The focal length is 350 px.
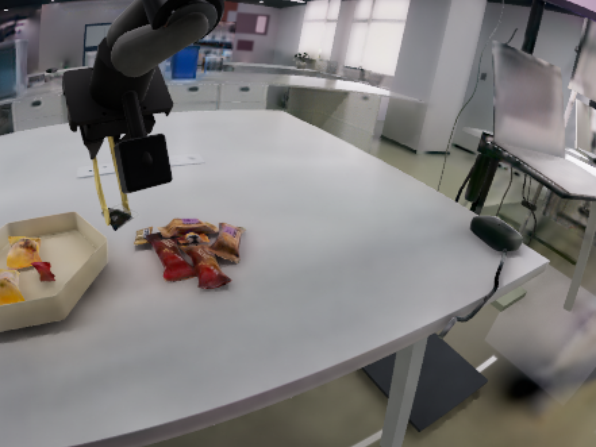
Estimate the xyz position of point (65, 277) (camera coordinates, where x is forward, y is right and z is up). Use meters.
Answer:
(0.358, -0.286, -0.059)

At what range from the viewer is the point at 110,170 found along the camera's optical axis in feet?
2.202

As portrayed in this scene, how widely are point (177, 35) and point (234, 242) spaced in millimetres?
273

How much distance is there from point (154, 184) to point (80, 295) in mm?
182

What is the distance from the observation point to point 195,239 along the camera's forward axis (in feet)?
1.475

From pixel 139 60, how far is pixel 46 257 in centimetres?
31.4

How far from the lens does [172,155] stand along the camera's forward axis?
77.8cm

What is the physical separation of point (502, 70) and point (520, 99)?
0.097 m

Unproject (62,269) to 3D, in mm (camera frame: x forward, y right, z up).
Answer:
(370, -300, -51)

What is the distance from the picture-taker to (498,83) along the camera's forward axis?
2.102 feet

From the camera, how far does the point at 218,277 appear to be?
1.270 feet

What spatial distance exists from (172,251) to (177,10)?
0.941ft

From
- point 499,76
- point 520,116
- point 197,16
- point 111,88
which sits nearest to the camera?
point 197,16

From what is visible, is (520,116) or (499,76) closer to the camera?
(499,76)

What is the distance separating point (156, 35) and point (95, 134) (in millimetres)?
109

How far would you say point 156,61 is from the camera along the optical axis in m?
0.236

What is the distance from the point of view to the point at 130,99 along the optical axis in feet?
0.845

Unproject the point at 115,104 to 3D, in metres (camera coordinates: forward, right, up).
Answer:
(0.265, -0.161, 0.104)

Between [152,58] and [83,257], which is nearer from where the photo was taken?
[152,58]

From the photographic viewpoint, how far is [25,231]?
1.347ft

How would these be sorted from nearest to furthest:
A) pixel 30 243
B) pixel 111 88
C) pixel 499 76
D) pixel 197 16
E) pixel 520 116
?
pixel 197 16
pixel 111 88
pixel 30 243
pixel 499 76
pixel 520 116

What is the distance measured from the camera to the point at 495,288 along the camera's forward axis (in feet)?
1.394

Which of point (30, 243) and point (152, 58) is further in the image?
point (30, 243)
